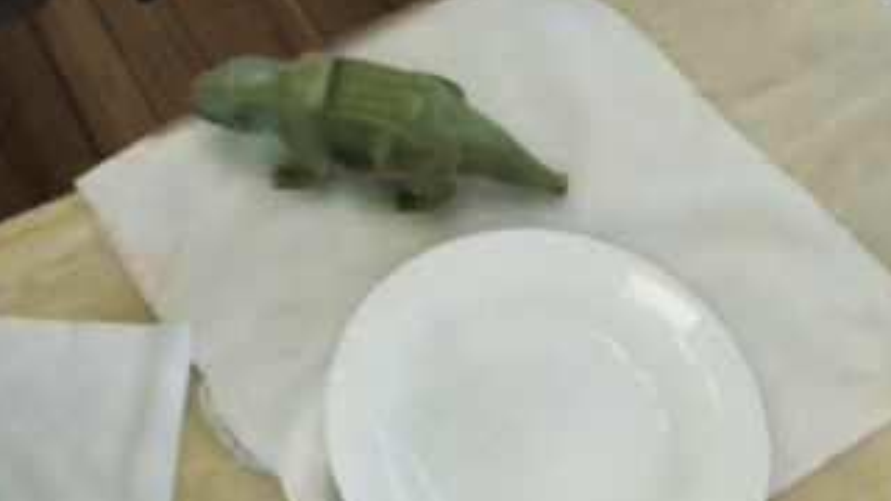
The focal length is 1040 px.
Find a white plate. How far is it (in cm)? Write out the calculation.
Location: (510, 410)
Edges: (326, 436), (767, 436)
Size in the image = 767 - 326 = 441 px
Physical size ≈ 17.1 cm
Depth = focal length * physical size / size in the image = 1040 * 17.1 / 441 = 40.3 cm
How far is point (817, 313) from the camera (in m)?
0.451
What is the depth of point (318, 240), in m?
0.459
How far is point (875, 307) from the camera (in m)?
0.454
